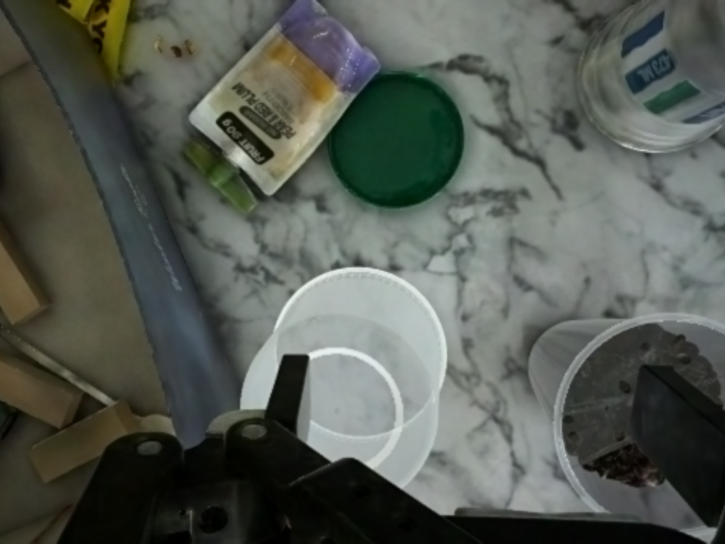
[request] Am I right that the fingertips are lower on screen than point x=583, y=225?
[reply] Yes.
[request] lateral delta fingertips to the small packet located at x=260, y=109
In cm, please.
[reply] Probably 9.0cm left.
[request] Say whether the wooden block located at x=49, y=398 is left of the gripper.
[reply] Yes
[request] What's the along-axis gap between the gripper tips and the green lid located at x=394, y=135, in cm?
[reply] Still 22.9cm.
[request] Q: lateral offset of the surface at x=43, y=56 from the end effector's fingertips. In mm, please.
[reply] Maybe 185mm left.
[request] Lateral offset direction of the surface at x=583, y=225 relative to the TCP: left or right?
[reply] The surface at x=583, y=225? right.
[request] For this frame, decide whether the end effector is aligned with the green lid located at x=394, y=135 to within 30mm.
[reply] No
